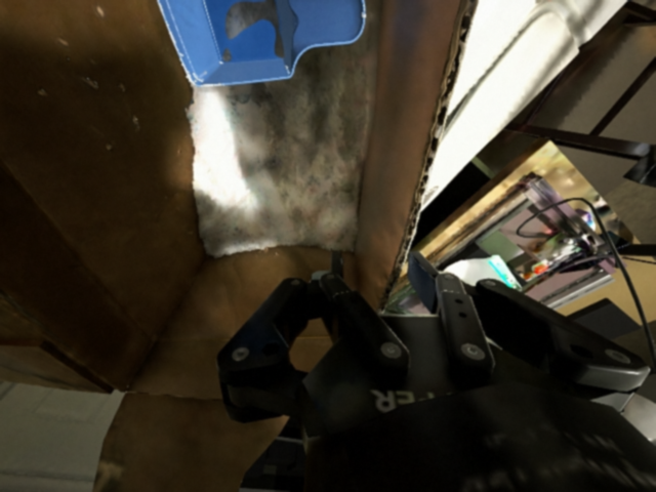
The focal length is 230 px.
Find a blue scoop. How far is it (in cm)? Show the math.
Pixel: (194, 34)
Edges: (173, 44), (349, 44)
Size in pixels = 349 - 173 = 176 px
Actual size ≈ 12.0 cm
Distance = focal length * actual size / size in pixels = 230 * 12.0 / 176 = 15.7 cm
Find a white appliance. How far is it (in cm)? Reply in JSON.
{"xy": [527, 57], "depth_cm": 28.2}
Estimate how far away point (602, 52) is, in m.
0.938
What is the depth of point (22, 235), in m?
0.091
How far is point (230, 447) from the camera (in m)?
0.127
